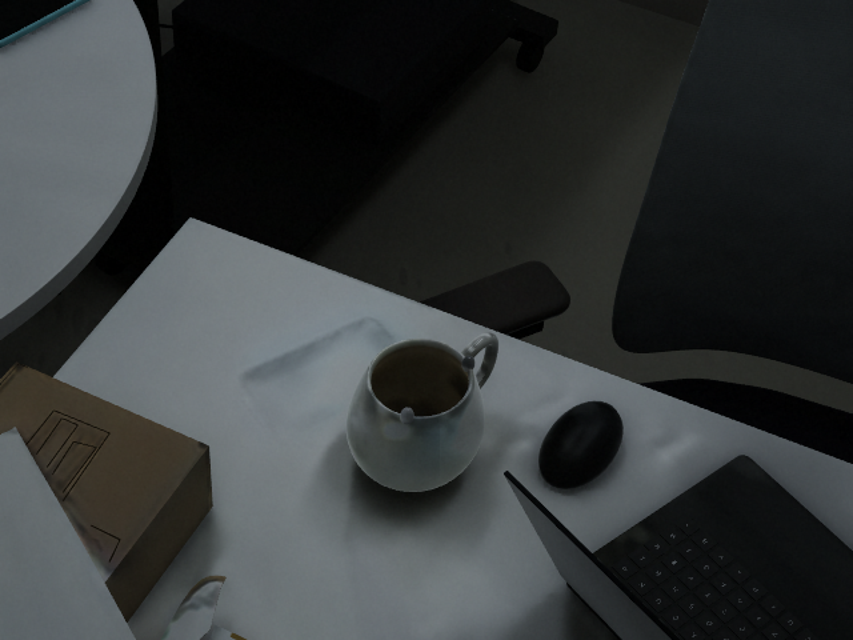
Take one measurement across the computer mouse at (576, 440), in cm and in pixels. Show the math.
Physical size ≈ 5.9 cm
Endpoints: (557, 421), (606, 470)
Apparent size = √((606 − 557)² + (470 − 421)²) = 69 px
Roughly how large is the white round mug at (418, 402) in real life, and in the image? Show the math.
Physical size ≈ 12.6 cm
Endpoints: (403, 490), (430, 338)
Apparent size = √((430 − 403)² + (490 − 338)²) = 154 px
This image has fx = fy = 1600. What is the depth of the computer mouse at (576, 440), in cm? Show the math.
Distance from the camera = focal length × physical size ÷ apparent size = 1600 × 5.9 ÷ 69 = 136.8 cm
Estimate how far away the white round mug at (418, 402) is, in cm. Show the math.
Distance from the camera = focal length × physical size ÷ apparent size = 1600 × 12.6 ÷ 154 = 130.9 cm
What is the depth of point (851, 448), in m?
1.70
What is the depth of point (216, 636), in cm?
120.3
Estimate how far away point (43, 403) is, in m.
1.27
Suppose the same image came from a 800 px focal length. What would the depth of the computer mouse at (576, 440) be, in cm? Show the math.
Distance from the camera = focal length × physical size ÷ apparent size = 800 × 5.9 ÷ 69 = 68.4 cm
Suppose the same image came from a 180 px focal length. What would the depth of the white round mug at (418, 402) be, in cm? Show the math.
Distance from the camera = focal length × physical size ÷ apparent size = 180 × 12.6 ÷ 154 = 14.7 cm
